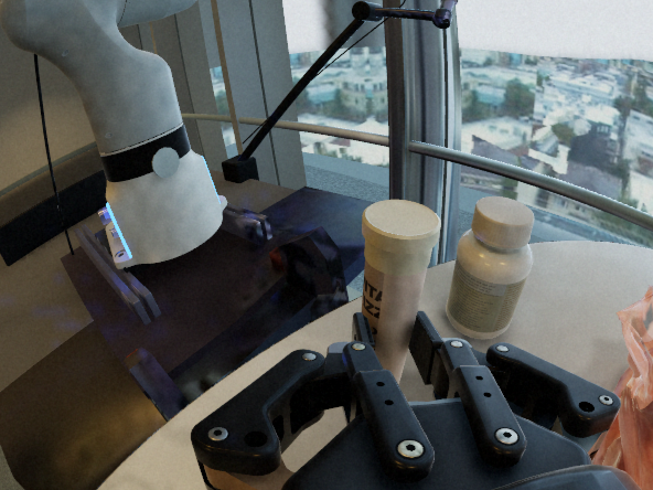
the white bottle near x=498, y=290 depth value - 0.192 m.
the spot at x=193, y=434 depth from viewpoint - 0.071 m.
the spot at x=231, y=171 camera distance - 0.698 m.
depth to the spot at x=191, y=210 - 0.372 m.
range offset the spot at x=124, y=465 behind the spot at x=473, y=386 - 0.065 m.
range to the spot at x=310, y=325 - 0.251 m.
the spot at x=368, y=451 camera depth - 0.070 m.
